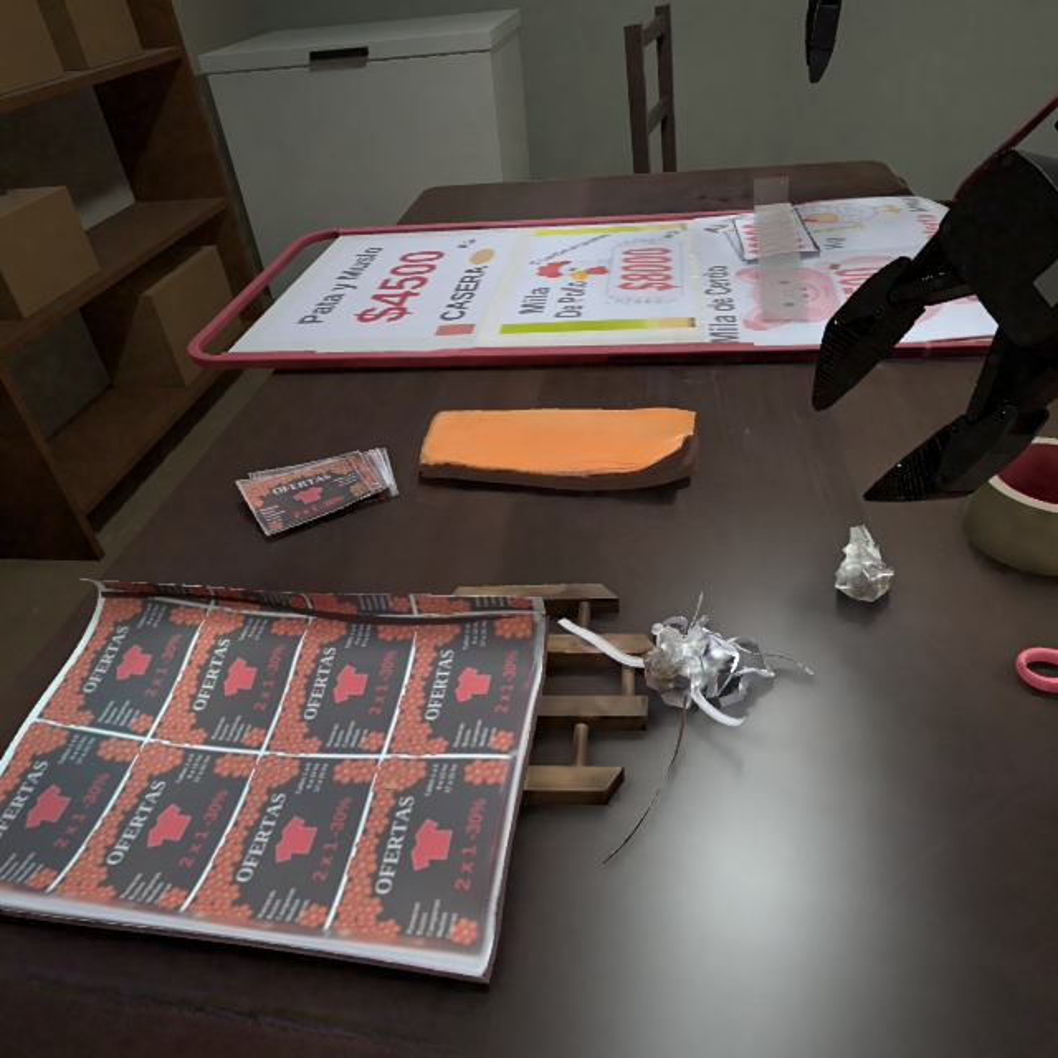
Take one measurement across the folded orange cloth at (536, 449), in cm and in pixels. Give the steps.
True span ~ 23.3 cm
Opposite edges: (421, 451), (699, 448)
Span in pixels = sqrt((699 - 421)**2 + (451 - 448)**2) = 278 px
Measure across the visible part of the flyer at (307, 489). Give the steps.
True span ~ 9.2 cm
Opposite edges: (251, 508), (358, 472)
Span in pixels = sqrt((358 - 251)**2 + (508 - 472)**2) = 113 px
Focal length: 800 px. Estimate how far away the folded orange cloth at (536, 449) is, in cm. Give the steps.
Depth = focal length * true span / span in pixels = 800 * 23.3 / 278 = 67.1 cm
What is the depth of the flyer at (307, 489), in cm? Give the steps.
Depth = focal length * true span / span in pixels = 800 * 9.2 / 113 = 65.1 cm
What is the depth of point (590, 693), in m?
0.478
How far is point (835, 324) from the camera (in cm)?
44.7
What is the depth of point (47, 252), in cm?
179.4
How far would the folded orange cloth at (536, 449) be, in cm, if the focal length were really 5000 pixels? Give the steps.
Depth = focal length * true span / span in pixels = 5000 * 23.3 / 278 = 419.1 cm
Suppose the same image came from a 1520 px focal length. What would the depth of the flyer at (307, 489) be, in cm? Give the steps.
Depth = focal length * true span / span in pixels = 1520 * 9.2 / 113 = 123.8 cm
